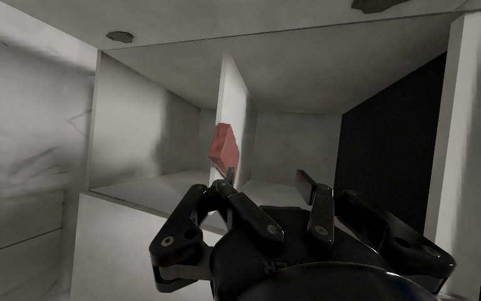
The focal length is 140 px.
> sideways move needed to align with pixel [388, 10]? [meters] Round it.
right 0.16 m
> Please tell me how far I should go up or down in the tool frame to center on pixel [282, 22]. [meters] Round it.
up 0.20 m
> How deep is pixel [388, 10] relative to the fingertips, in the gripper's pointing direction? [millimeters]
70 mm
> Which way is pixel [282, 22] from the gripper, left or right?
right
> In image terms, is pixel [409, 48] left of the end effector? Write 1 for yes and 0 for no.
0
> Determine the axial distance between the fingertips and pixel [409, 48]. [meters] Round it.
0.12 m
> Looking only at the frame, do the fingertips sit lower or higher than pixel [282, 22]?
lower
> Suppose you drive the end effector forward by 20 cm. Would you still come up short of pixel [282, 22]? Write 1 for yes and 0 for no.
0
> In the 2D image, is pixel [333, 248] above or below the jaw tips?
below
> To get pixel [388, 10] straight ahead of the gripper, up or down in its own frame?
up
